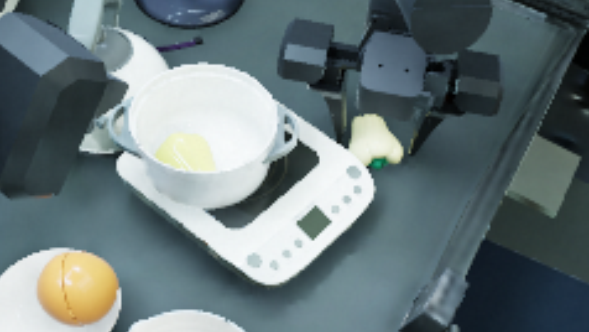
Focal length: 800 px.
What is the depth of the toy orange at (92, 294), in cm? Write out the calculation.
Real size ≈ 5.4 cm
Edge pixels: (78, 250), (101, 319)
Size in pixels = sqrt((101 - 78)^2 + (319 - 250)^2) = 73 px
Distance from the camera = focal length * real size / size in pixels = 800 * 5.4 / 73 = 59.2 cm
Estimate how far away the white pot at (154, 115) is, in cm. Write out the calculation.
Real size ≈ 12.2 cm
Edge pixels: (152, 79), (258, 185)
Size in pixels = sqrt((258 - 152)^2 + (185 - 79)^2) = 150 px
Distance from the camera = focal length * real size / size in pixels = 800 * 12.2 / 150 = 65.1 cm
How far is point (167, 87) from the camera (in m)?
0.659
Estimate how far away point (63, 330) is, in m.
0.620
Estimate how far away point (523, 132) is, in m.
0.784
